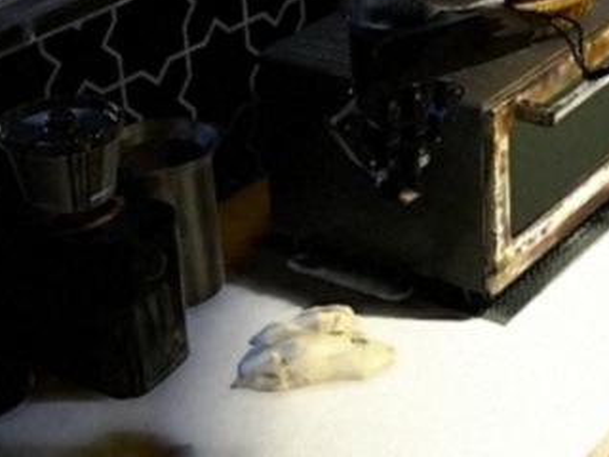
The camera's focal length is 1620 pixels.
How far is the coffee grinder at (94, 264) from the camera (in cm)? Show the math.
Actual size ≈ 31.0 cm
Edges: (73, 95), (111, 397)
Size in the image = √((111 - 73)² + (397 - 95)²) = 304 px
Depth = focal length × actual size / size in the image = 1620 × 31.0 / 304 = 165.2 cm
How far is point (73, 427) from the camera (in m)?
1.596
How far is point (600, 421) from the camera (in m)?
1.581
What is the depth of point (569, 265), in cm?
185.7
